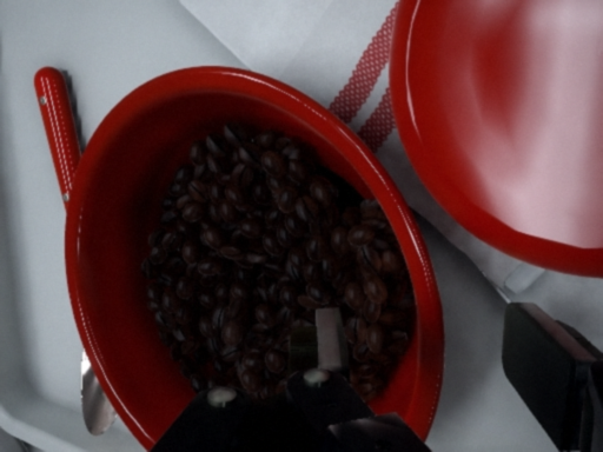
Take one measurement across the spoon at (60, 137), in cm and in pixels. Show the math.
Real size ≈ 1.4 cm
Edges: (48, 141), (76, 134)
Size in the image = √((76 − 48)² + (141 − 134)²) = 29 px
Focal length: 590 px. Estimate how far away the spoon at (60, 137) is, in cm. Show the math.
Distance from the camera = focal length × real size / size in the image = 590 × 1.4 / 29 = 28.5 cm
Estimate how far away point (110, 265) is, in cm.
25.5
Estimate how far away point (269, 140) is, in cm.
22.4
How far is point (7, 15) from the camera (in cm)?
32.2
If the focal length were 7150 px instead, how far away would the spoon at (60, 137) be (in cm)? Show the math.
Distance from the camera = focal length × real size / size in the image = 7150 × 1.4 / 29 = 345.2 cm
